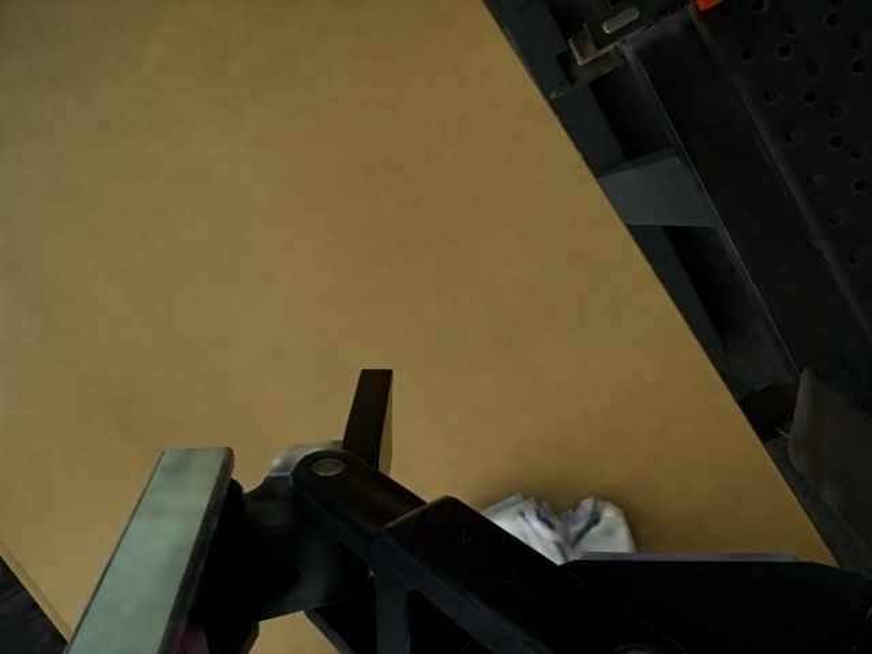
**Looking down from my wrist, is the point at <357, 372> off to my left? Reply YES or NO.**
YES.

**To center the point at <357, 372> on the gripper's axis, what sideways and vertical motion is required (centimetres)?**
Left by 8.6 cm / down by 11.2 cm.

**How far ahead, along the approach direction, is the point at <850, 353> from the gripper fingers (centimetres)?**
Approx. 23.6 cm.

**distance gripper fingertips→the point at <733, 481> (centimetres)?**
Approx. 32.8 cm.

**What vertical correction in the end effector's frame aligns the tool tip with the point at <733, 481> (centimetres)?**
Down by 17.5 cm.

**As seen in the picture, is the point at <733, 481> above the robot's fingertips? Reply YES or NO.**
NO.

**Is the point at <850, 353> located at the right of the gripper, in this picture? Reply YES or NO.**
YES.

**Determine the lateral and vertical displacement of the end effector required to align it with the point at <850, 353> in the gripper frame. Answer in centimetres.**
Right by 20.4 cm / down by 9.0 cm.

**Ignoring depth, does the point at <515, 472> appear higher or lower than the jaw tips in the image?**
Lower.

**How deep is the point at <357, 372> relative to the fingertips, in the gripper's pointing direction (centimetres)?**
Approx. 25.7 cm.

